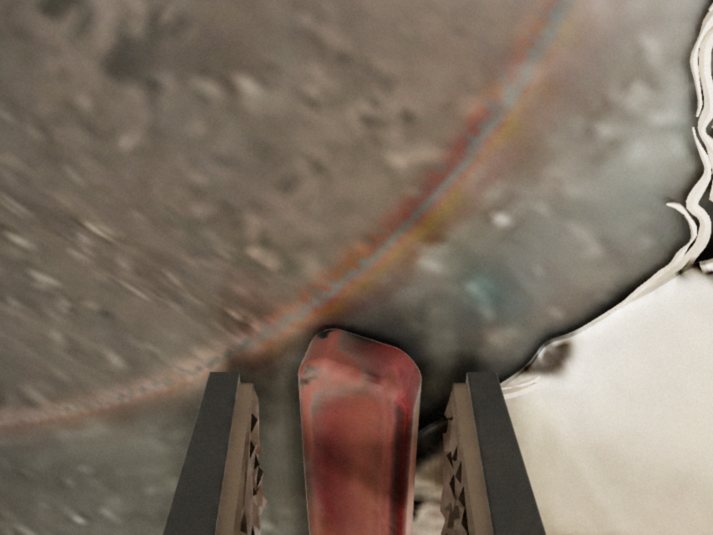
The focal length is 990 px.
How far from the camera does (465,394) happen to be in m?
0.133

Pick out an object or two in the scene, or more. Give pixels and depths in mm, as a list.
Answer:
- knife (372,492): 143 mm

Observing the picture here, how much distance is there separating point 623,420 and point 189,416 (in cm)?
6.4

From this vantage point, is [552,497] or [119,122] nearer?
[119,122]

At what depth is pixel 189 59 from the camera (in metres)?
0.120

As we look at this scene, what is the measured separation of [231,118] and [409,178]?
0.024 m

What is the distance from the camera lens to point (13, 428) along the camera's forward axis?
15.5 centimetres

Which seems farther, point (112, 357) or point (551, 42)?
point (112, 357)

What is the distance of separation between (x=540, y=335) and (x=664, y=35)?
45 millimetres

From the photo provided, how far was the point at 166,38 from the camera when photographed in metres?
0.119

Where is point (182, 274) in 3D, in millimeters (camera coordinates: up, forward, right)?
(-1, 138, -24)

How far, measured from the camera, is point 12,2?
117 millimetres

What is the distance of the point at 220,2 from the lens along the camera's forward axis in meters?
0.116

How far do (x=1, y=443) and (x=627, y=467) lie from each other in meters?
0.096

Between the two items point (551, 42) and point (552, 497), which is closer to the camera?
point (551, 42)

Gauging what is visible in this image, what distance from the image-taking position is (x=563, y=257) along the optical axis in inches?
5.26

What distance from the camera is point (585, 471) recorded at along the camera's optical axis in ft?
0.466

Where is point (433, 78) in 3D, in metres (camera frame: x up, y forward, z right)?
(0.023, 0.120, 0.009)
